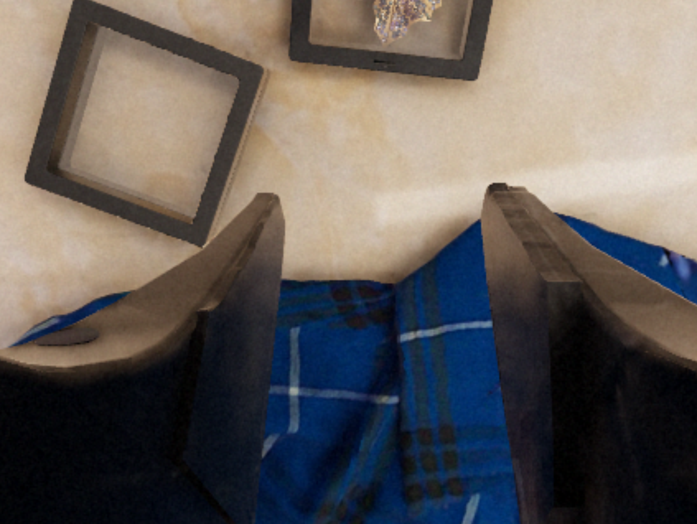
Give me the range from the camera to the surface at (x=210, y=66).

0.246 m

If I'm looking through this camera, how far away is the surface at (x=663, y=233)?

0.278 m

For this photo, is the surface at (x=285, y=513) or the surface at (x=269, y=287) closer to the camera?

the surface at (x=269, y=287)

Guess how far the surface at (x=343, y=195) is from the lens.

0.277 m

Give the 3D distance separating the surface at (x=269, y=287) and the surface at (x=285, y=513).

0.172 m

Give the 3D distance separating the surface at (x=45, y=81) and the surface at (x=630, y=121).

0.226 m

